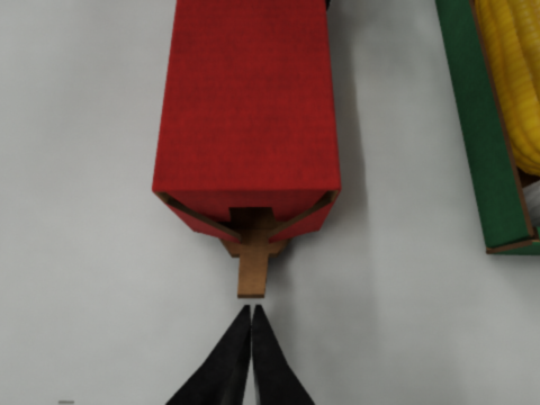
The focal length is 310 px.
less depth (the tray at column 512, row 227 vs the carton at column 267, row 95) - The carton
less depth (pixel column 179, row 60 vs pixel column 424, row 290) - Pixel column 179, row 60
less depth (pixel column 282, row 195 vs pixel column 9, row 217) - Pixel column 282, row 195
less depth (pixel column 523, row 374 vs pixel column 98, row 120) - Pixel column 523, row 374
